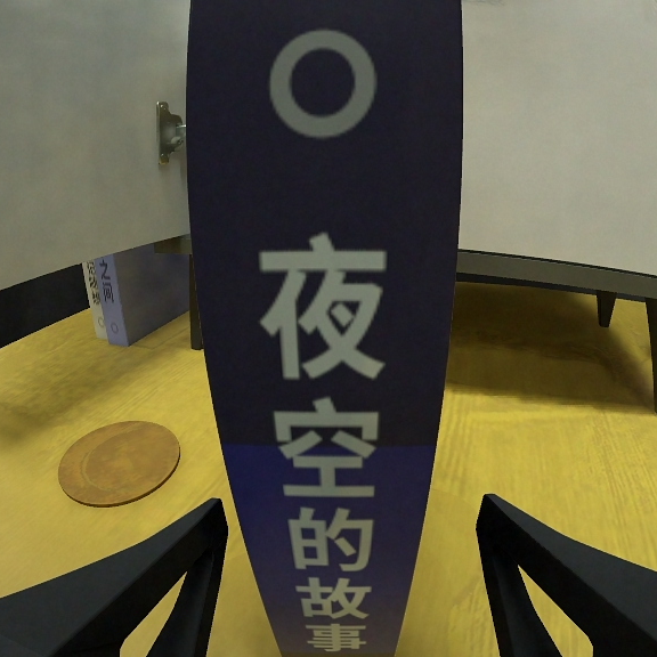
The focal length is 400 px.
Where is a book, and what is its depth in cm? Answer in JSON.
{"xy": [314, 143], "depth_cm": 4.8}
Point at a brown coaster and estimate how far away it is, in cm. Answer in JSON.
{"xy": [128, 468], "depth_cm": 24.2}
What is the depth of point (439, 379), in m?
0.061
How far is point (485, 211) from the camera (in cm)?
27.5
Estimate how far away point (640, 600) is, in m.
0.040
